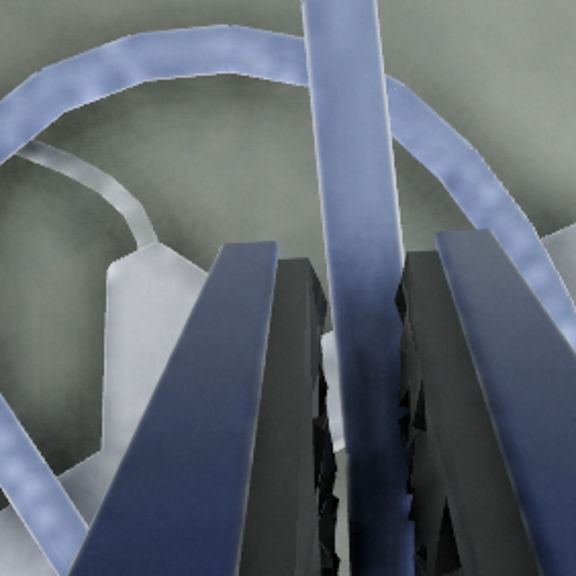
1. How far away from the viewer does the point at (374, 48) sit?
93mm
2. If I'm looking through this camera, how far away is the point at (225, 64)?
149mm
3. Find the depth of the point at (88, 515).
142mm
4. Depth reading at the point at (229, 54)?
149mm
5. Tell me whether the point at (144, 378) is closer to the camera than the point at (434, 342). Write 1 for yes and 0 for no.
0
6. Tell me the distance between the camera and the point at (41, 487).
137mm
